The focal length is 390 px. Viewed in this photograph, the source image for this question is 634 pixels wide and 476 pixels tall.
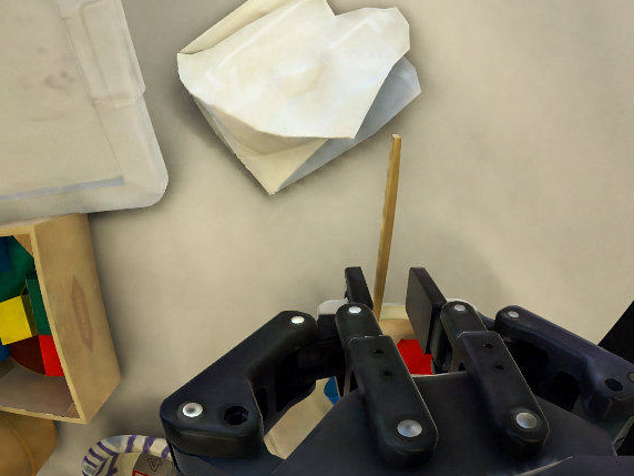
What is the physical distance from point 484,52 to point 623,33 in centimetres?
14.5

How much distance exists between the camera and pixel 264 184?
22.9 cm

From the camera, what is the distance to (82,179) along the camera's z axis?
0.695 ft

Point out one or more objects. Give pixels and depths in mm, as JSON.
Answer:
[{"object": "wooden box", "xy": [91, 361], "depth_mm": 222}, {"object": "white crumpled tissue", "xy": [341, 85], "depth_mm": 191}]

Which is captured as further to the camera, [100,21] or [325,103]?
[325,103]

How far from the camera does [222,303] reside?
253 mm

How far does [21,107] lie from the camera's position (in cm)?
16.7

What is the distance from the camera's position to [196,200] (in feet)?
0.783

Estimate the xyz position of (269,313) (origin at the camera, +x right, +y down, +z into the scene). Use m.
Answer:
(-0.031, 0.050, 0.255)

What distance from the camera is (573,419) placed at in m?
0.073

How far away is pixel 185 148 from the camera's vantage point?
0.761ft

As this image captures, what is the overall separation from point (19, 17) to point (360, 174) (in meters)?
0.213

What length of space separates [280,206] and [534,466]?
0.664 feet

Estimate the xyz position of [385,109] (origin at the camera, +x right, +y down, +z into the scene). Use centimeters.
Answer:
(3.9, -7.2, 21.2)

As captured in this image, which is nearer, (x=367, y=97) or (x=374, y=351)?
(x=374, y=351)

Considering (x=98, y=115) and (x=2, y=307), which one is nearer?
(x=98, y=115)

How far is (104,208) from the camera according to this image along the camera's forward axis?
0.739 feet

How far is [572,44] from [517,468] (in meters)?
0.289
